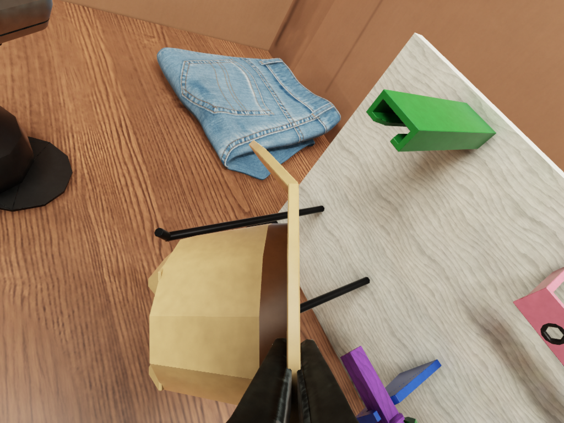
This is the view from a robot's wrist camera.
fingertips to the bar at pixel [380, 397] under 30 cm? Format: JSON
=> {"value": true}
